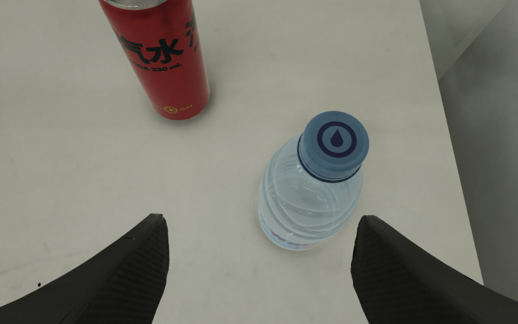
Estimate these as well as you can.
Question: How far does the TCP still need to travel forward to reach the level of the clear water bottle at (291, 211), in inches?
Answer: 3.1 in

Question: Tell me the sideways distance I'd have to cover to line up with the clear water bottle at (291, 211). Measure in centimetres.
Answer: right: 1.8 cm

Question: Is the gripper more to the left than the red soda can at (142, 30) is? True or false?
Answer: false

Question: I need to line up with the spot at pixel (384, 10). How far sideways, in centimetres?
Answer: right: 13.8 cm

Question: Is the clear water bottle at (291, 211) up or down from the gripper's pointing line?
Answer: down

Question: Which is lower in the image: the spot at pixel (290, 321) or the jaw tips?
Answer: the spot at pixel (290, 321)

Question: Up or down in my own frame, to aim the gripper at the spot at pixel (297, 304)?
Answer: down

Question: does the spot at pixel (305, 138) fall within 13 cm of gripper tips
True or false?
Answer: true

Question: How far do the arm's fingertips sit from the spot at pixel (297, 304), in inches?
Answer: 7.7 in

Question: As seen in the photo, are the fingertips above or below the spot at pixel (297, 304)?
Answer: above

